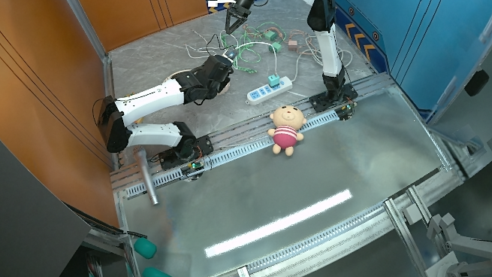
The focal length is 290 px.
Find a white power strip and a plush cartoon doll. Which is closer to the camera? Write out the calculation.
White power strip: pixel (253, 95), depth: about 109.5 cm
Plush cartoon doll: pixel (285, 125), depth: about 97.9 cm
Compare the depths: 97.9 < 109.5
Closer to the camera: plush cartoon doll
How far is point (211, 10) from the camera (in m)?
1.45
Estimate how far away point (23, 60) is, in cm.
58.9
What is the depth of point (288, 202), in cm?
91.8
